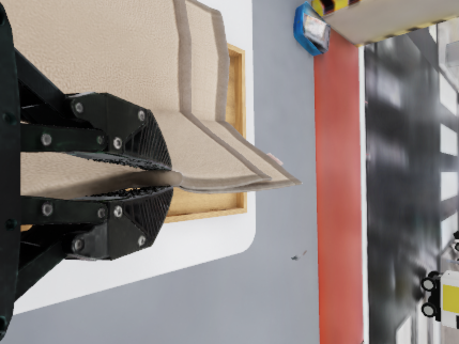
claw tip to the wooden tray wall @ 238,87 distance: 32.5 centimeters
